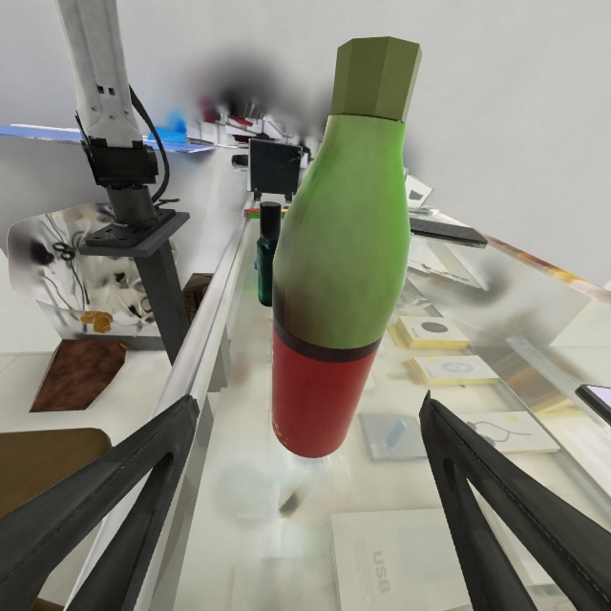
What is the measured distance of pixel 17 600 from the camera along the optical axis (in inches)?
1.59

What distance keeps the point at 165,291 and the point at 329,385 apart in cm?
50.3

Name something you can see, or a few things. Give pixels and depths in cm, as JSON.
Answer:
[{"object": "black square panel", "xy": [263, 167], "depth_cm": 64.8}]

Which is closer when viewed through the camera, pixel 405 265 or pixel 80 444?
pixel 405 265

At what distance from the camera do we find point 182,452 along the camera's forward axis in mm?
89

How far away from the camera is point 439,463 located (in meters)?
0.083

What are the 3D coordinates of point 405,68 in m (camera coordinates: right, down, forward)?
(0.026, -0.063, 0.063)

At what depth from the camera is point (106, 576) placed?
0.067m

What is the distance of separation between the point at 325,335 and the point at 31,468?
2.050 ft

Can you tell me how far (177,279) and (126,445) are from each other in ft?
1.746

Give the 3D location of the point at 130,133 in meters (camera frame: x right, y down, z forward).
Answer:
(-0.238, -0.234, 0.323)

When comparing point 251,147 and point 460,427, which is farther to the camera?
point 251,147

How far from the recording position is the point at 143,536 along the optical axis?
2.82 inches

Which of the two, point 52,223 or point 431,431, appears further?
point 52,223

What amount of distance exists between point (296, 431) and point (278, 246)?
0.343ft

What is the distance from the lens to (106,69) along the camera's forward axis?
0.858 feet

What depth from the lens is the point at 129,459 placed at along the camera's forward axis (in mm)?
64

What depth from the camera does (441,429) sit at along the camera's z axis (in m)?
0.081
